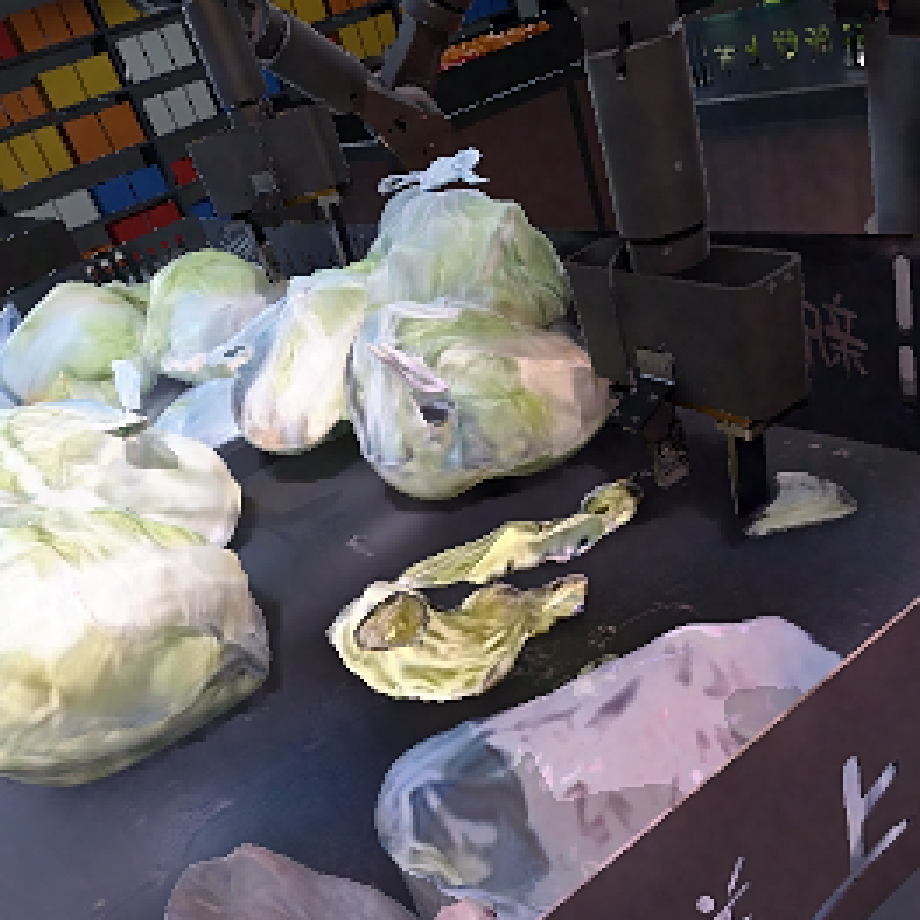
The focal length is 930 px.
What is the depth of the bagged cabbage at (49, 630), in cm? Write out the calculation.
True span ≈ 16.5 cm
Endpoints: (24, 783), (71, 507)
Apparent span = √((71 - 24)² + (783 - 507)²) = 280 px
Distance = focal length · true span / apparent span = 930 · 16.5 / 280 = 54.8 cm
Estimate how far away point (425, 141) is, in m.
1.11
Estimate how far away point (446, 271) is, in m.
0.75
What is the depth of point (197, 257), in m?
1.20
